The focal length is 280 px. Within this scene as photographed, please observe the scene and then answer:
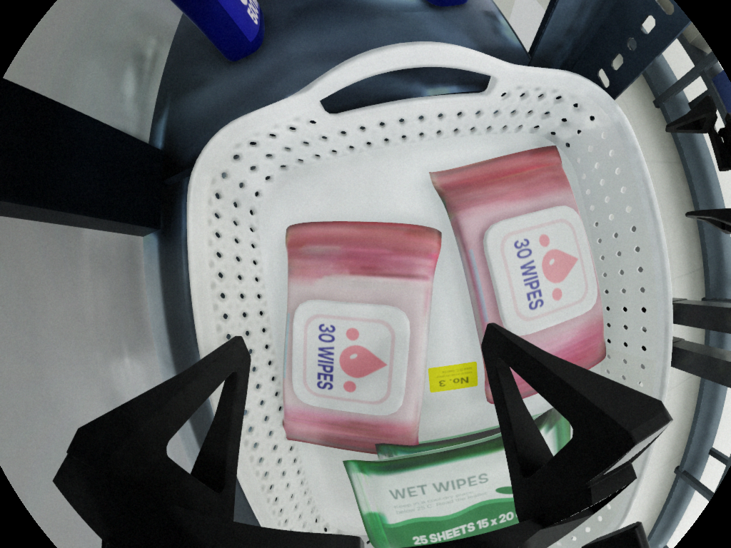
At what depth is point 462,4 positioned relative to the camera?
178 mm

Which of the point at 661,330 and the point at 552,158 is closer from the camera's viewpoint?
the point at 661,330

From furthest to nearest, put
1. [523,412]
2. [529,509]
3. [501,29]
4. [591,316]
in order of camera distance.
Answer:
[501,29], [591,316], [523,412], [529,509]

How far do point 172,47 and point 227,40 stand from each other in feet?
0.589

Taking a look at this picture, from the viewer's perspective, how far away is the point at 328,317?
6.32 inches

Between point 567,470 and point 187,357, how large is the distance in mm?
271

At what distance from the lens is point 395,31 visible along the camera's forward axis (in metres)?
0.188

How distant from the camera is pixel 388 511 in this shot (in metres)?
0.134

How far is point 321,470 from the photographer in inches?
7.42

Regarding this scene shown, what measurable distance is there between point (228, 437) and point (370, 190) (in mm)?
164

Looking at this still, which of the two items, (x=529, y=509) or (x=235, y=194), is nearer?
(x=529, y=509)

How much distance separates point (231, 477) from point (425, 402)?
134mm

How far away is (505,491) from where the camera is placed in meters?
0.122

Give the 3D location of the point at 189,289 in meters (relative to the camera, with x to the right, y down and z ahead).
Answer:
(-0.152, 0.013, 0.214)

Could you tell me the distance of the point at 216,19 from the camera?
151 mm

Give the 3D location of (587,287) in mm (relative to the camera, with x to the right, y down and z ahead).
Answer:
(133, 8, 135)

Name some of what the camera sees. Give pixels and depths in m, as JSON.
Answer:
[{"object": "pink wipe packet", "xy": [373, 364], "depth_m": 0.156}]

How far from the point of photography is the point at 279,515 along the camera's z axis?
14.3cm
